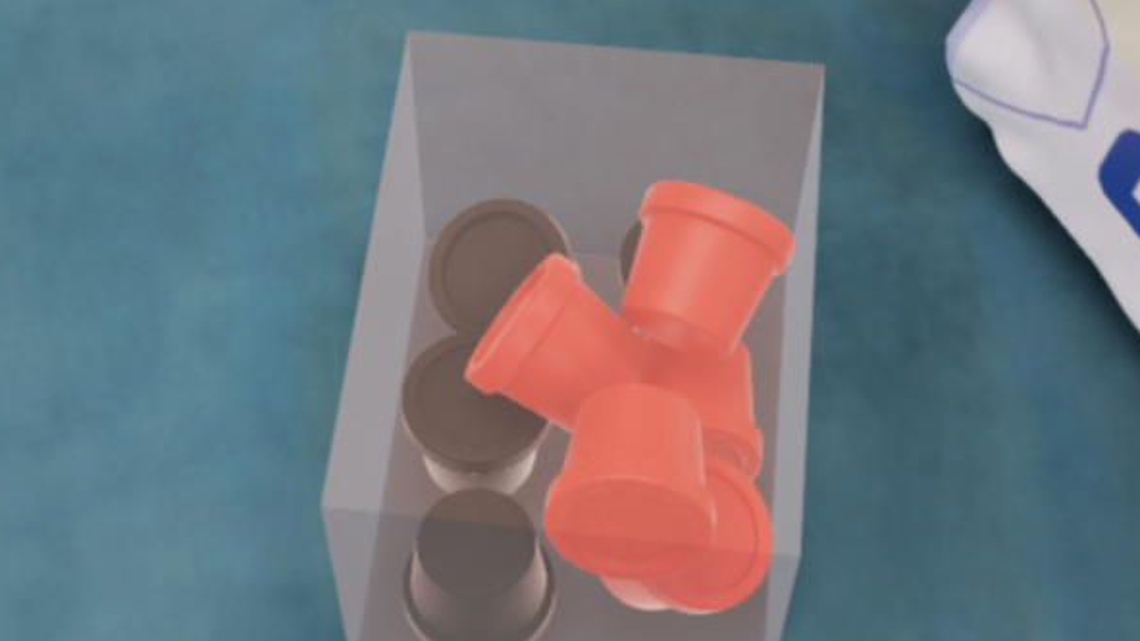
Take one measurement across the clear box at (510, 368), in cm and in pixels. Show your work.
Actual size ~ 8.4 cm
Opposite edges: (348, 355), (808, 393)
Apparent size = sqrt((808 - 348)**2 + (393 - 355)**2) = 462 px
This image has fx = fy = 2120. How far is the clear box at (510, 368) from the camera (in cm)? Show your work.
Depth = focal length * actual size / apparent size = 2120 * 8.4 / 462 = 38.5 cm
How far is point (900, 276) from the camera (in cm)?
48.8
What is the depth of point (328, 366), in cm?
47.8
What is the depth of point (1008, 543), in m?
0.45
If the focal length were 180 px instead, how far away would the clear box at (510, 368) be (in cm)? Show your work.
Depth = focal length * actual size / apparent size = 180 * 8.4 / 462 = 3.3 cm
